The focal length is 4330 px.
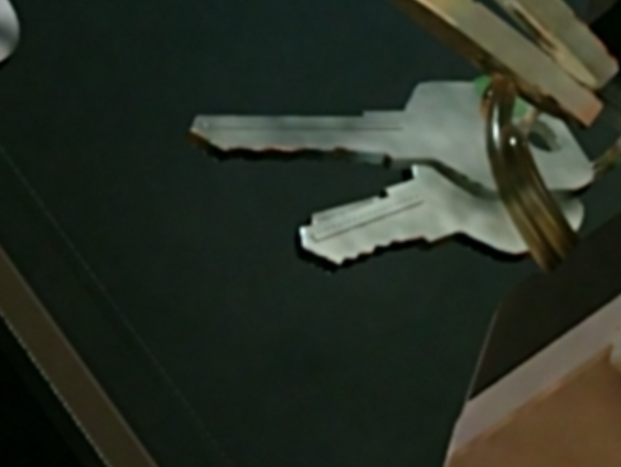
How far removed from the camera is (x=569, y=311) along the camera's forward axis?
250 mm

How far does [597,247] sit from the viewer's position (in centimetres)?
25.3

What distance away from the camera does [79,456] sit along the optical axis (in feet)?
1.558

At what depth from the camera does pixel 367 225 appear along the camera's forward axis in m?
0.510

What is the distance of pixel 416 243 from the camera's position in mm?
514

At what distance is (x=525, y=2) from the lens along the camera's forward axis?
26.0cm

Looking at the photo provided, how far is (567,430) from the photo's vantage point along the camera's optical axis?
246mm

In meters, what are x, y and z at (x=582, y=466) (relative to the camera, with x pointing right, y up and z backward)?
(0.016, -0.013, -0.248)

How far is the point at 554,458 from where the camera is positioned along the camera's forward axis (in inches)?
9.76

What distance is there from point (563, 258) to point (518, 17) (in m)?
0.018

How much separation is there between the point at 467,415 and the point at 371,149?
268 millimetres

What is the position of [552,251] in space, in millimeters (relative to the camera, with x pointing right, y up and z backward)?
(15, -1, -261)

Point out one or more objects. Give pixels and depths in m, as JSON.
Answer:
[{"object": "small keys", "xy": [409, 213], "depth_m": 0.515}]
